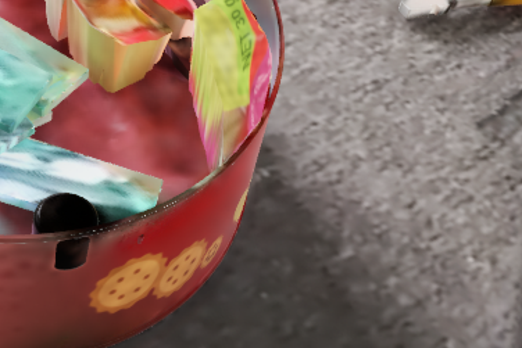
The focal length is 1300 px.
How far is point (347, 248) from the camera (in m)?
0.586
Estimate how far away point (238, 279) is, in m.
0.569
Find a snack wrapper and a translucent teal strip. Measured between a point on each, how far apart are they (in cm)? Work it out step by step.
Snack wrapper: pixel (221, 27), depth ≈ 48.1 cm
Translucent teal strip: pixel (39, 164), depth ≈ 50.0 cm
Difference across the image ≈ 8.5 cm
Depth difference = 50.0 - 48.1 = 1.9 cm
Straight-line distance = √(difference across the image² + depth difference²) = √(8.5² + 1.9²) = 8.7 cm
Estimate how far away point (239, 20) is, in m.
0.487
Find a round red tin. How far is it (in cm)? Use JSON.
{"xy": [18, 282], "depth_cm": 48.3}
